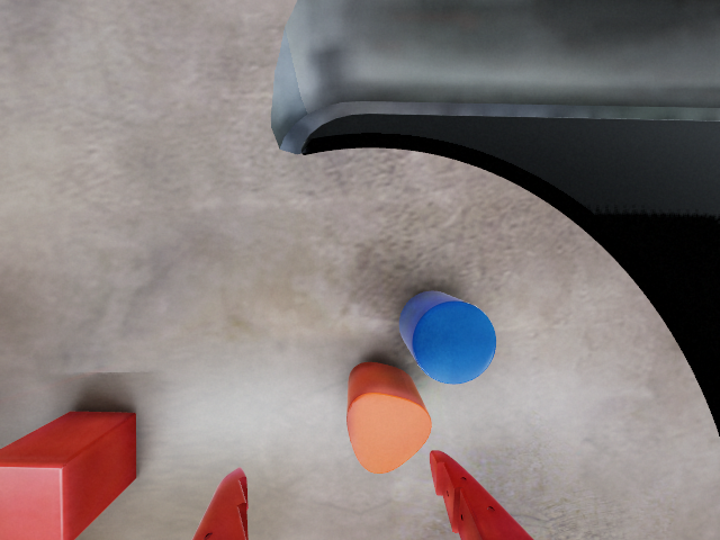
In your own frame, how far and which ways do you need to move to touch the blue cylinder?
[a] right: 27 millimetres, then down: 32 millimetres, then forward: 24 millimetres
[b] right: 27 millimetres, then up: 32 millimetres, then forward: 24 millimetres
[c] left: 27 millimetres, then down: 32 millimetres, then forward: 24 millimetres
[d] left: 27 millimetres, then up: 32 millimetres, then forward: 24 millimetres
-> [b] right: 27 millimetres, then up: 32 millimetres, then forward: 24 millimetres
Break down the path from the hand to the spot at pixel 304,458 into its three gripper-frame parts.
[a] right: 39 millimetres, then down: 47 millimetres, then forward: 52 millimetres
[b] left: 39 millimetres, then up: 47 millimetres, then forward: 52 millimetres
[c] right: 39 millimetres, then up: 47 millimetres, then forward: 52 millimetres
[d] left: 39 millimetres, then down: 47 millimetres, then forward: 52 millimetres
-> [d] left: 39 millimetres, then down: 47 millimetres, then forward: 52 millimetres
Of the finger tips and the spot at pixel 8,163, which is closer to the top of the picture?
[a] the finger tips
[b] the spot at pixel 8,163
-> [b] the spot at pixel 8,163
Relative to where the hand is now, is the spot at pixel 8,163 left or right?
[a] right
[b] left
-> [b] left
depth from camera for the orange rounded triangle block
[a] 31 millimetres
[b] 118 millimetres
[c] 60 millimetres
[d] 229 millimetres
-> [b] 118 millimetres
